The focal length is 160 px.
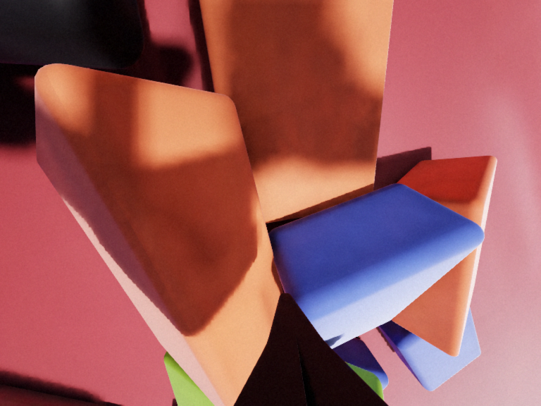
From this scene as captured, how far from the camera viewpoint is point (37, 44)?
80 millimetres

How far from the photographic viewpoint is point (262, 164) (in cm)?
13.4

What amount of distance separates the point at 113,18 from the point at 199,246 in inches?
4.85

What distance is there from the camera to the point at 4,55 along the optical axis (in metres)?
0.087

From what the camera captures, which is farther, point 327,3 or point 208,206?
point 327,3

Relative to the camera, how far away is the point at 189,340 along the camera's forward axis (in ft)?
0.246

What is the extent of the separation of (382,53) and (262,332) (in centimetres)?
23.9

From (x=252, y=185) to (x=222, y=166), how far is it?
0.026 metres

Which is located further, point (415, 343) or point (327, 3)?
point (415, 343)

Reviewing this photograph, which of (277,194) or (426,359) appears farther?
(426,359)

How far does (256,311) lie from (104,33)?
7.13 inches

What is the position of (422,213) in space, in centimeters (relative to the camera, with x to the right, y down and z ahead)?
(11.9, 0.8, 12.4)

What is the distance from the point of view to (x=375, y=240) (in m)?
0.114

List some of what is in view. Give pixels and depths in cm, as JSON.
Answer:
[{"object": "orange block", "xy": [163, 213], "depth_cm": 6.2}, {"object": "blue block", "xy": [326, 259], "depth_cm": 11.1}]

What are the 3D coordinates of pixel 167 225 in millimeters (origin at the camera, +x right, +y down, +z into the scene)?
(-41, 9, 63)

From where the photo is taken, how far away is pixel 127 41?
9.3 centimetres

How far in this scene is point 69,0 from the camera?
67 mm

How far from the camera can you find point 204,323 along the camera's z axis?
0.076m
